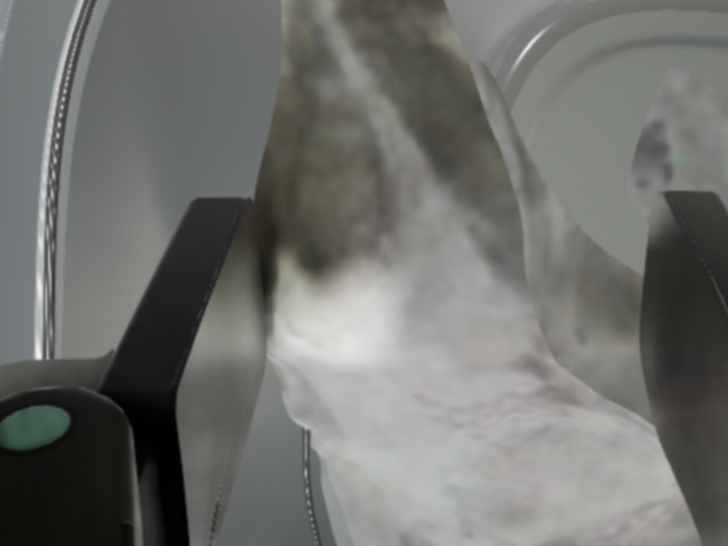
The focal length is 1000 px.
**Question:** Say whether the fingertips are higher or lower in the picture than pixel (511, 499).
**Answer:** The fingertips are higher in the picture.

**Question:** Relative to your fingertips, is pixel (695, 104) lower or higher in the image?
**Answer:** In the image, pixel (695, 104) appears higher than the fingertips.

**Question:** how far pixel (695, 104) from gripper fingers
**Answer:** The straight-line distance between the gripper tips and pixel (695, 104) is 5.1 centimetres.

